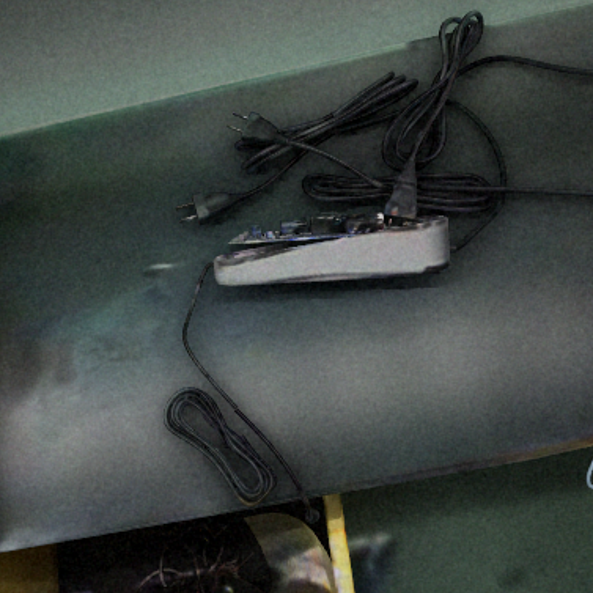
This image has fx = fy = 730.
Camera-to-bundled black cable located at <445, 79> range in inches? Round it. Number only.
Answer:
25
Camera-to-pixel <438, 419> range in inches? Round it. Number only.
Answer:
24
Camera-to-pixel <156, 211> range in inches? Round it. Number only.
Answer:
26
